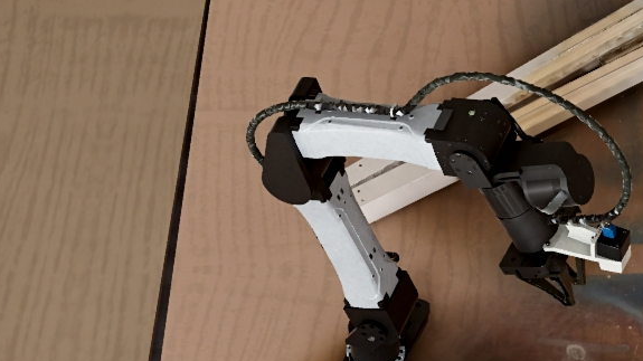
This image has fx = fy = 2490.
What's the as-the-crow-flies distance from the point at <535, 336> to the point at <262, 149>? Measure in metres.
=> 0.50 m
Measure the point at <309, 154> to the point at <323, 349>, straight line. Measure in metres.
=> 0.44 m
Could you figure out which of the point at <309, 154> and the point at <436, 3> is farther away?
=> The point at <436, 3>
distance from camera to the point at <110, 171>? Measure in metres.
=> 3.42 m
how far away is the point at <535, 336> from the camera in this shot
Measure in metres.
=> 3.17 m
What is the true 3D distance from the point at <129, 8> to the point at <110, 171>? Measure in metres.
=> 0.31 m
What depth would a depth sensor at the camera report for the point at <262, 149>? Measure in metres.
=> 3.42 m
